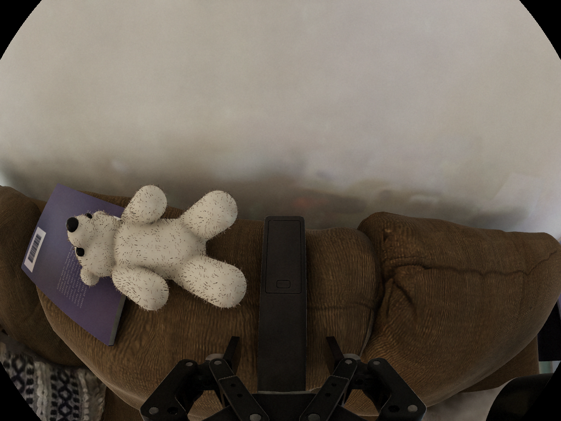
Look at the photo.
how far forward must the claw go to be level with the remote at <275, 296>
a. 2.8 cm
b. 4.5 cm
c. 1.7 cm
c.

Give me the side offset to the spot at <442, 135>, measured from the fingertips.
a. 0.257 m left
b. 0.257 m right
b.

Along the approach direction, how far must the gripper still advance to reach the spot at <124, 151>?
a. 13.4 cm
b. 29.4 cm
a.

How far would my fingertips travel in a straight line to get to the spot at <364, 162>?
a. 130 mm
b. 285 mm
b.

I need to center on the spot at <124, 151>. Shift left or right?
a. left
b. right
a.

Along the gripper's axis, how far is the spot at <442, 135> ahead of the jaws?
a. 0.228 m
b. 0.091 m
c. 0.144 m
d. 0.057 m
b.

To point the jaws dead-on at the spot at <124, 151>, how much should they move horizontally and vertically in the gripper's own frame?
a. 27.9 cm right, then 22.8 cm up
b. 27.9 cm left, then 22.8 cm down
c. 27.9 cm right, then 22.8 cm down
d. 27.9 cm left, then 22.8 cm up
d.

